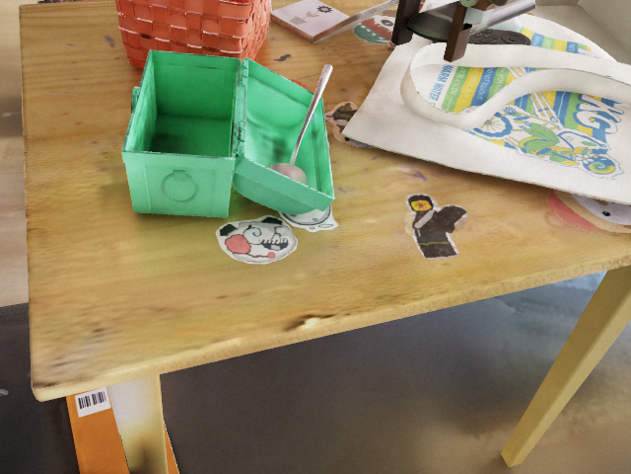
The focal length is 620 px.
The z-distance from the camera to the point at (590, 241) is 48.6 cm.
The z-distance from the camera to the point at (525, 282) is 45.4 cm.
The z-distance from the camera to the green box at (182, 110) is 54.4 cm.
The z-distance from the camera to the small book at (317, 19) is 69.8 cm.
